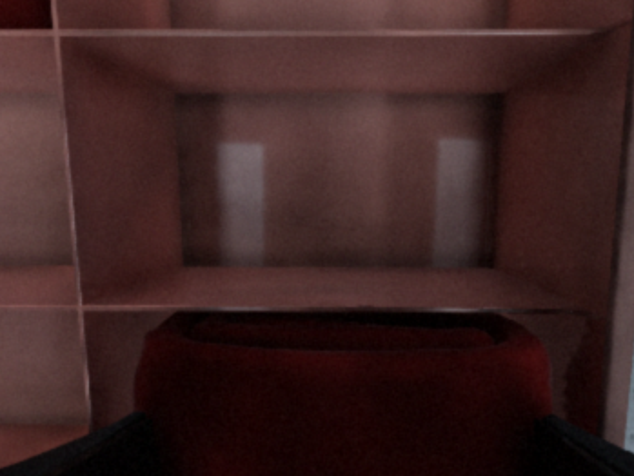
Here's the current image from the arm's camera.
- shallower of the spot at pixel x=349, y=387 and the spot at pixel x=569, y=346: the spot at pixel x=349, y=387
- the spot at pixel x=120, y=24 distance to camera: 15.1 cm
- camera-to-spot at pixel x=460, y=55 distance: 12.9 cm
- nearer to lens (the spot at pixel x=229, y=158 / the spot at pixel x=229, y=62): the spot at pixel x=229, y=62
